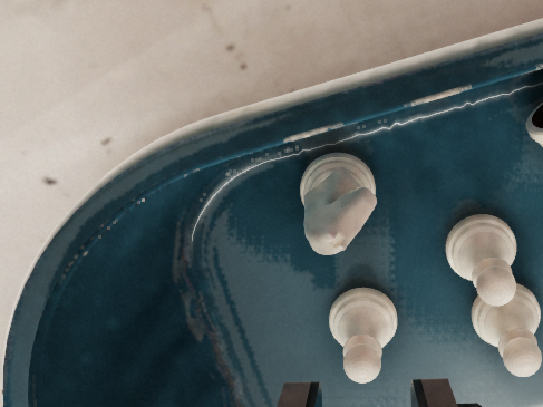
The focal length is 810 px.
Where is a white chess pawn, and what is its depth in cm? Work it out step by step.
Pixel: (360, 323)
Opposite edges: (338, 342), (396, 323)
Size in the image = sqrt((396 - 338)**2 + (342 - 323)**2) = 61 px
Physical size ~ 1.4 cm
Distance from the camera = focal length * physical size / size in the image = 810 * 1.4 / 61 = 18.6 cm
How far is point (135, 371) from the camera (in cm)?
16.8
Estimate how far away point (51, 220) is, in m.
0.190
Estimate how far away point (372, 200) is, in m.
0.159
